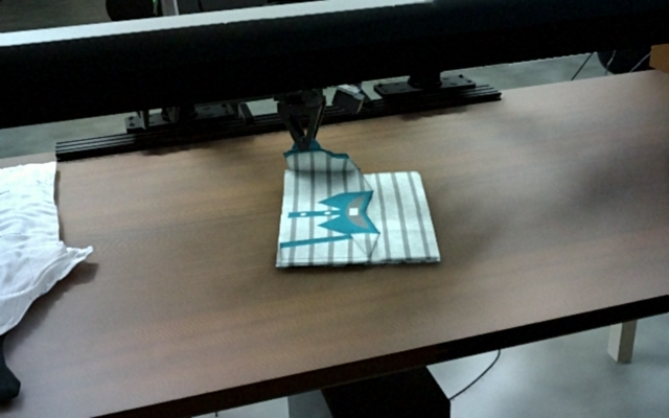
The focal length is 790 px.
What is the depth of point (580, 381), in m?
1.954
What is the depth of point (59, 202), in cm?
127.5
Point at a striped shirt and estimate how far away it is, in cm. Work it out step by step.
Location: (391, 227)
Edge pixels: (283, 203), (426, 199)
Span in the image = sqrt((426 - 283)**2 + (203 - 199)**2) = 143 px
True span ~ 21.7 cm
Distance = focal length * true span / span in the image = 790 * 21.7 / 143 = 119.9 cm
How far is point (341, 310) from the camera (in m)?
0.955
